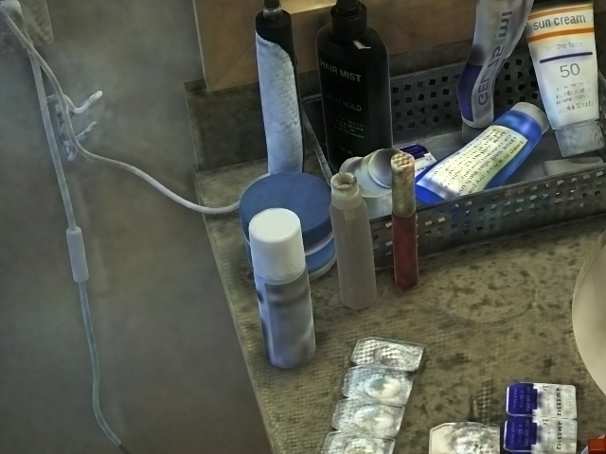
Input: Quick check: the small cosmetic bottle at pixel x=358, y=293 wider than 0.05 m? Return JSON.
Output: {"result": false}
